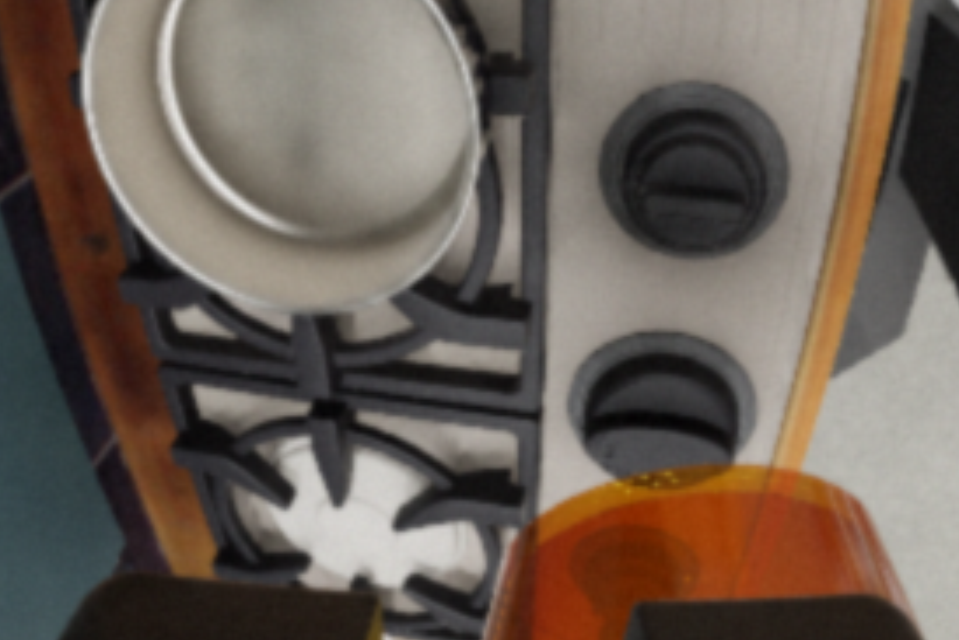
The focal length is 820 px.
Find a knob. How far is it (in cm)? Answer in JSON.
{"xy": [624, 403], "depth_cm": 24.7}
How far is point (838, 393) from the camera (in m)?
0.924
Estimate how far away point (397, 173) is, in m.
0.208
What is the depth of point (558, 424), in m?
0.277
